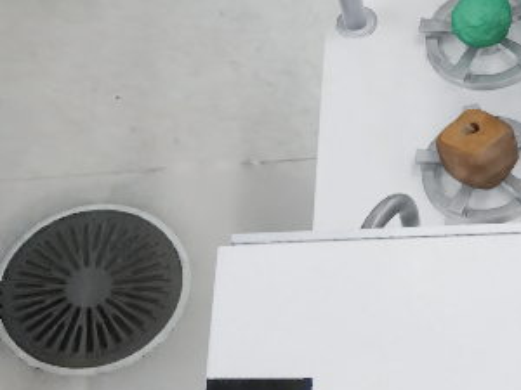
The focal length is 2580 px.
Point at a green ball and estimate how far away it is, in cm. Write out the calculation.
Pixel: (494, 9)
Edge pixels: (450, 17), (512, 17)
Span in the image = 512 - 450 = 62 px
Physical span: about 6.5 cm
Depth = focal length * physical span / span in the image = 2580 * 6.5 / 62 = 270.5 cm
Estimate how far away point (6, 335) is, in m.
3.146
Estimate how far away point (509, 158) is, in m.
2.610
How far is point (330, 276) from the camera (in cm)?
216.7
